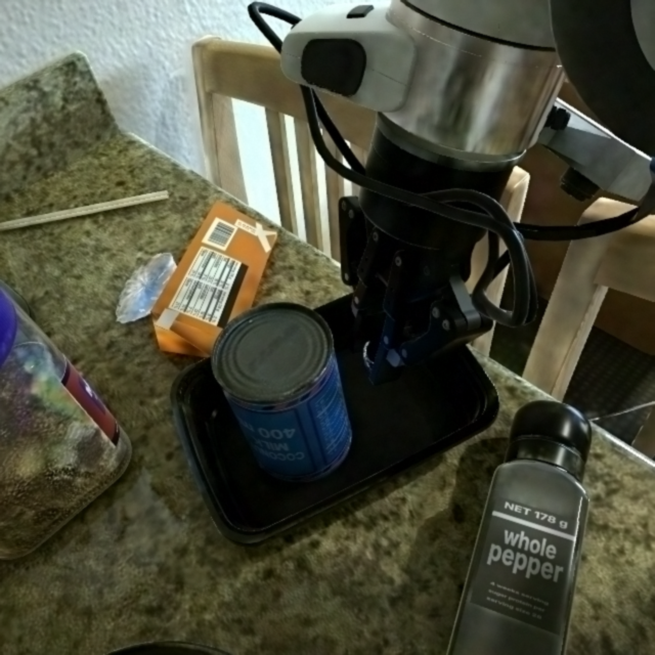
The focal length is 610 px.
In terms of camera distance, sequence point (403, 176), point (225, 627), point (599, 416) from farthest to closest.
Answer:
point (599, 416) → point (225, 627) → point (403, 176)

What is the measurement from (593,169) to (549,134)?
0.094ft

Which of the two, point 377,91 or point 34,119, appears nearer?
point 377,91

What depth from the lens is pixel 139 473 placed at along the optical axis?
0.456m

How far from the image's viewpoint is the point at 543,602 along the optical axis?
0.314 metres

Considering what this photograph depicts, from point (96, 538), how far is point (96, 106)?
1.696 feet

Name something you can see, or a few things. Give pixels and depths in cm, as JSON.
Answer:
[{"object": "orange packet", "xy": [185, 314], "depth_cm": 49.5}, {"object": "drinking straw", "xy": [12, 223], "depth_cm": 65.9}, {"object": "blue container", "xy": [273, 382], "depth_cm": 35.5}, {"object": "spice bottle", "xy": [518, 592], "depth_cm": 31.9}]

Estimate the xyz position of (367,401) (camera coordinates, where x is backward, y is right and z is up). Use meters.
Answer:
(-0.465, 0.031, -0.057)

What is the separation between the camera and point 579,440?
14.84 inches

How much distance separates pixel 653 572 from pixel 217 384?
1.043 ft

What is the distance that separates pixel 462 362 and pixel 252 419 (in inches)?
6.36

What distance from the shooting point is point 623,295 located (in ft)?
4.826

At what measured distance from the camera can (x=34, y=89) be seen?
663 mm

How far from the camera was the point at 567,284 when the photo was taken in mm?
517

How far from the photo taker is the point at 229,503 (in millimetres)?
407

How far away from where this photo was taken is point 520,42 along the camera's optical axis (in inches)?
9.49

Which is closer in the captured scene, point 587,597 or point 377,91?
point 377,91

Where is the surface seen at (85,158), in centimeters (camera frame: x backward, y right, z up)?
(-73.6, -29.3, 20.5)
